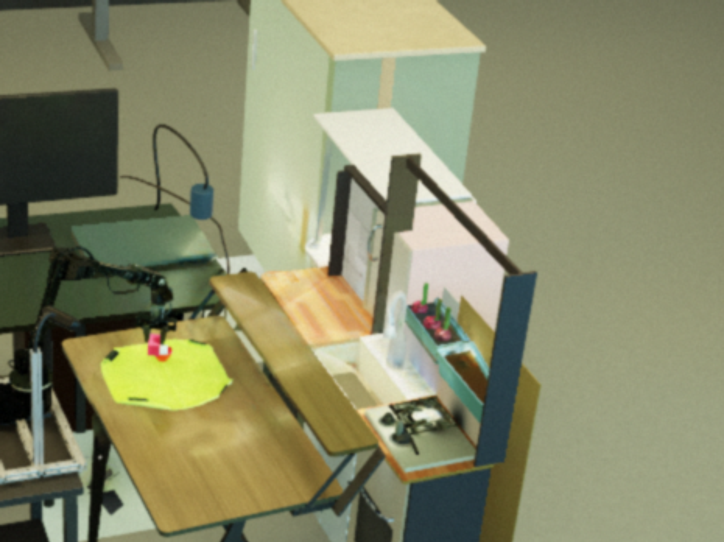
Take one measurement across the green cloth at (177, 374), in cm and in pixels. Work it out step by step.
Real size ≈ 29.8 cm
Edge pixels: (102, 374), (225, 374)
Size in the image = 225 - 102 = 123 px
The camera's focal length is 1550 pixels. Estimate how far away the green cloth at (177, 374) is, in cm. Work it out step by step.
Distance from the camera = focal length · real size / size in the image = 1550 · 29.8 / 123 = 375.5 cm
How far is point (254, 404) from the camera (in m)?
3.74
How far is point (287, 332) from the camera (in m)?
3.80
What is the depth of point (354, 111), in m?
4.86
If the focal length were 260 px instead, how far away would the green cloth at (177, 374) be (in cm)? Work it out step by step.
Distance from the camera = focal length · real size / size in the image = 260 · 29.8 / 123 = 63.0 cm
